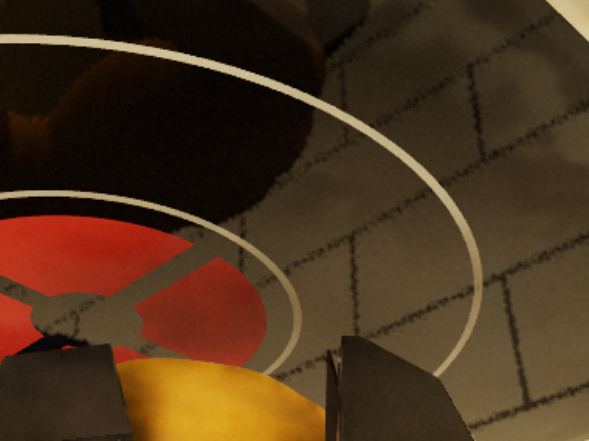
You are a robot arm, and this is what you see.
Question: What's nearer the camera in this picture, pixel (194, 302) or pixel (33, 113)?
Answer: pixel (33, 113)

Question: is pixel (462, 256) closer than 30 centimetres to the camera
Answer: yes

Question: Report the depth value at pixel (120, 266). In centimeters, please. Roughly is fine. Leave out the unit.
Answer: 13

